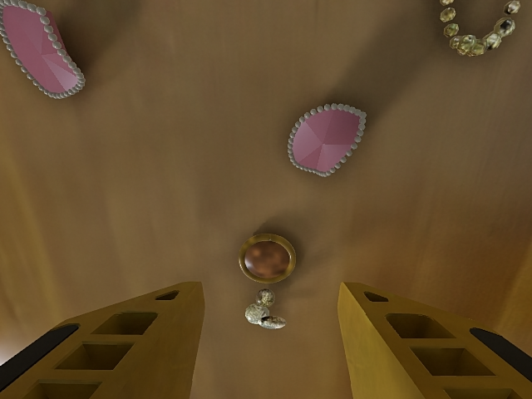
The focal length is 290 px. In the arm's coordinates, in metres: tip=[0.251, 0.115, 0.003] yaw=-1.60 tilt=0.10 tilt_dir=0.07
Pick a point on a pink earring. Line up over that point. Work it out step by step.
Pink earring: at (46, 54)
Where the gripper would land: (270, 244)
Offset right in the image ≈ -0.066 m
Offset up in the image ≈ 0.072 m
Image right, in the arm's axes = (cos(yaw), sin(yaw)) = (cos(-1.60), sin(-1.60)) = (-0.029, -1.000)
Image up, in the arm's axes = (-sin(yaw), cos(yaw)) = (1.000, -0.029)
Move = offset right × image right + offset up × image up = -0.066 × (-0.029, -1.000) + 0.072 × (1.000, -0.029) = (0.074, 0.064) m
New position = tip + move = (0.251, 0.115) + (0.074, 0.064) = (0.325, 0.179) m
Length of the move = √(0.074² + 0.064²) = 0.098 m
Lined up already (within 0.02 m)? 0.098 ≥ 0.02, so no
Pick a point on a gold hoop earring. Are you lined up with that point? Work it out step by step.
Gold hoop earring: at (470, 47)
Where the gripper would land: (270, 244)
Offset right in the image ≈ 0.060 m
Offset up in the image ≈ 0.072 m
Image right, in the arm's axes = (cos(yaw), sin(yaw)) = (cos(-1.60), sin(-1.60)) = (-0.029, -1.000)
Image up, in the arm's axes = (-sin(yaw), cos(yaw)) = (1.000, -0.029)
Move = offset right × image right + offset up × image up = 0.060 × (-0.029, -1.000) + 0.072 × (1.000, -0.029) = (0.070, -0.062) m
New position = tip + move = (0.251, 0.115) + (0.070, -0.062) = (0.321, 0.053) m
Length of the move = √(0.070² + (-0.062)²) = 0.094 m
Lined up (within 0.02 m)? 0.094 ≥ 0.02, so no
